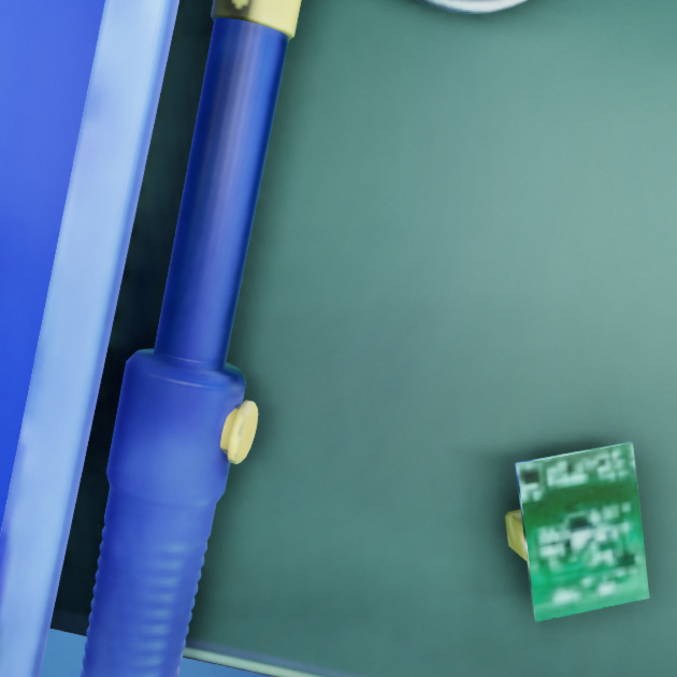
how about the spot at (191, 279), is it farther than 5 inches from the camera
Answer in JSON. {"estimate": true}
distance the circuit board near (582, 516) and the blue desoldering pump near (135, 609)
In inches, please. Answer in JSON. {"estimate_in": 5.2}
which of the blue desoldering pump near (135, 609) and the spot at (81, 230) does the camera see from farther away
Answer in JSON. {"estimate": "blue desoldering pump near (135, 609)"}
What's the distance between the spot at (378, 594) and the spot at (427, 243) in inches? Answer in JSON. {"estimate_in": 4.4}
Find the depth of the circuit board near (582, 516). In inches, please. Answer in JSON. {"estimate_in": 10.3}
